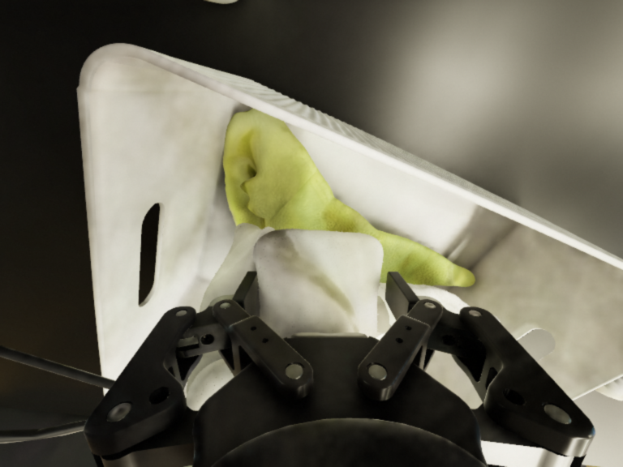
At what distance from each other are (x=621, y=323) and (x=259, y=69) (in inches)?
14.87

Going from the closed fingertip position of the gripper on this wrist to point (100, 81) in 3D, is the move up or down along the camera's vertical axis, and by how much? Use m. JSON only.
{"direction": "up", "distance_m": 0.086}

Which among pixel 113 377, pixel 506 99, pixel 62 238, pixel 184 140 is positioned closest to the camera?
pixel 184 140

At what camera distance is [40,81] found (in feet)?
0.74

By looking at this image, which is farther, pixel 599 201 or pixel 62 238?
pixel 62 238

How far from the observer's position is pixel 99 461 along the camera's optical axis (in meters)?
0.07

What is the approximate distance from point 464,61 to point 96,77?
267mm

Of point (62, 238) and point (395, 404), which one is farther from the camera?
point (62, 238)

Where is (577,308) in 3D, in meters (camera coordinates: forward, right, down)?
(0.234, 0.251, 0.071)

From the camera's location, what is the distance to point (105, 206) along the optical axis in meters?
0.12

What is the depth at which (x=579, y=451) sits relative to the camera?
0.216ft

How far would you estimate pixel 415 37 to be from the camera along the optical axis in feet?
0.69

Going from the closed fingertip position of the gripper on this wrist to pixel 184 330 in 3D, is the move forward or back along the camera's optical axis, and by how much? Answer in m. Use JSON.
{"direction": "back", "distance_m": 0.072}

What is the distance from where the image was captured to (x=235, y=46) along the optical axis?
212 mm

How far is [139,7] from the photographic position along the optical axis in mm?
198

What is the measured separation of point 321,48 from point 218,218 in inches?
8.14

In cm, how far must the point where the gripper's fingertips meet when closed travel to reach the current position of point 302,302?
5.7

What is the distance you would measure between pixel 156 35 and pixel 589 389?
1.558ft

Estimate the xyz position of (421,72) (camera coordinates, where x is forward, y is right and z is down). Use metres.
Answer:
(0.224, 0.099, -0.145)

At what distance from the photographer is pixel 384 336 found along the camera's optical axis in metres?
0.09

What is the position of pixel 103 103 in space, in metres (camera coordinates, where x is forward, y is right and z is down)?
(0.096, -0.081, -0.051)

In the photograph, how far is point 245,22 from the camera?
0.668ft

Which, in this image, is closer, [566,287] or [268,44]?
[268,44]

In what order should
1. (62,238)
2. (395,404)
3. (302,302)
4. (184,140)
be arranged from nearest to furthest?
(395,404), (302,302), (184,140), (62,238)

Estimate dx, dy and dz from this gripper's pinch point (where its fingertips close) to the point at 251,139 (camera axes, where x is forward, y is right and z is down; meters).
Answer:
(0.043, -0.061, -0.115)

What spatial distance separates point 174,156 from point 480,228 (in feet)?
1.12

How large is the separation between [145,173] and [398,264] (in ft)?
0.84
